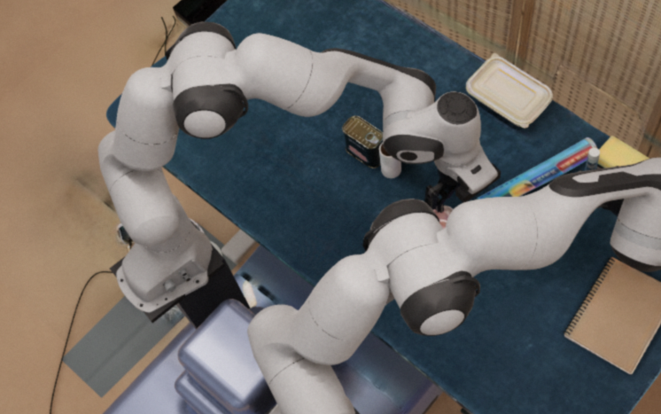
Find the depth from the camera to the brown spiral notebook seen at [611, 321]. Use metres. 1.85
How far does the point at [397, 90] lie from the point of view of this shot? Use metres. 1.66
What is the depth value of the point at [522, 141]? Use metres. 2.08
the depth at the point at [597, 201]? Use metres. 1.34
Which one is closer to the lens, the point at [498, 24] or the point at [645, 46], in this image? point at [645, 46]
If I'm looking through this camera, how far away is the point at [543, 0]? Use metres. 2.50
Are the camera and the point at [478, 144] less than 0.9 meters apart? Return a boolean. false
